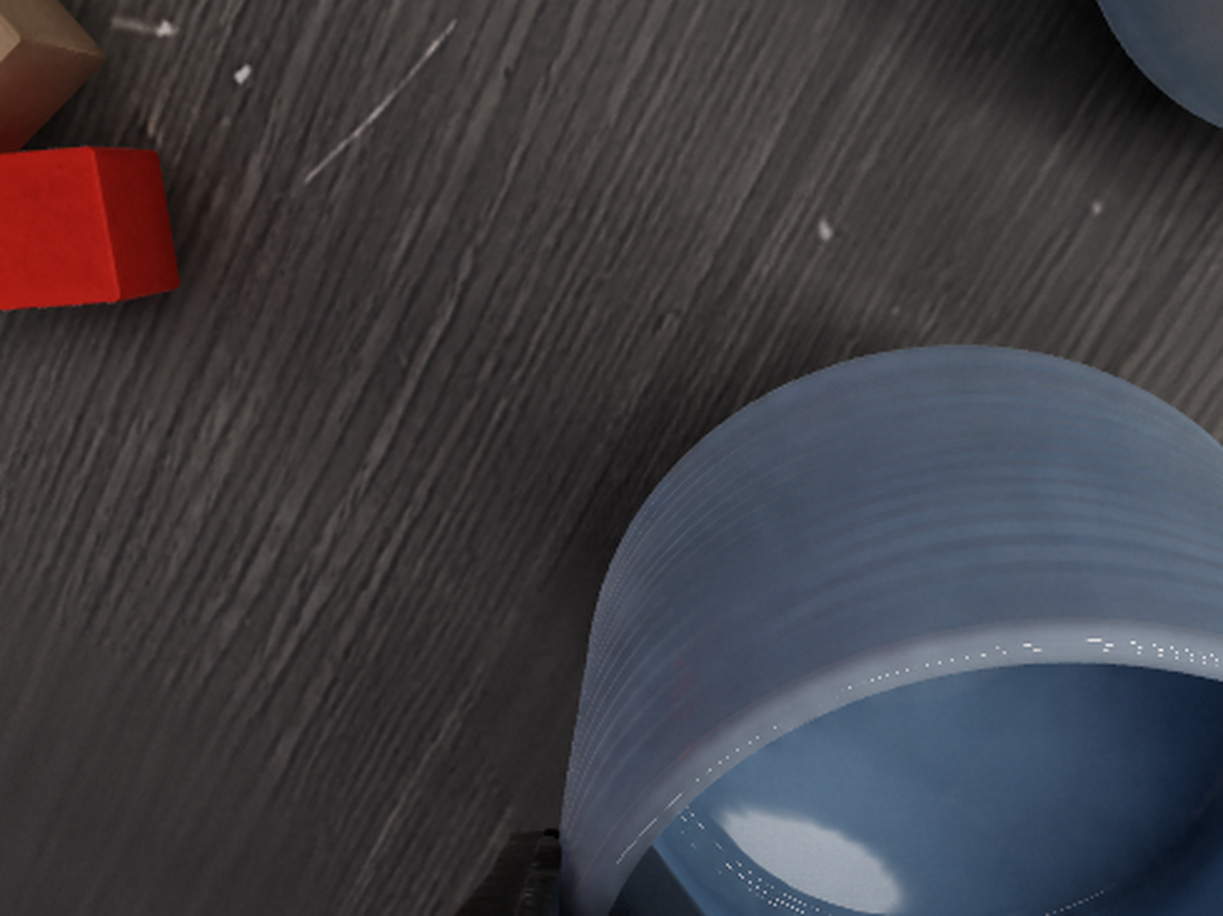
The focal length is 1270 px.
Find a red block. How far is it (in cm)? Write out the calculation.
Position in the image: (103, 243)
Edges: (54, 150), (66, 306)
Size in the image = sqrt((66 - 54)**2 + (306 - 150)**2) = 156 px
Real size ~ 2.4 cm
Depth = focal length * real size / size in the image = 1270 * 2.4 / 156 = 19.5 cm
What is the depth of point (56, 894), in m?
0.261
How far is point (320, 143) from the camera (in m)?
0.218
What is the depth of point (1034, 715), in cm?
18.7
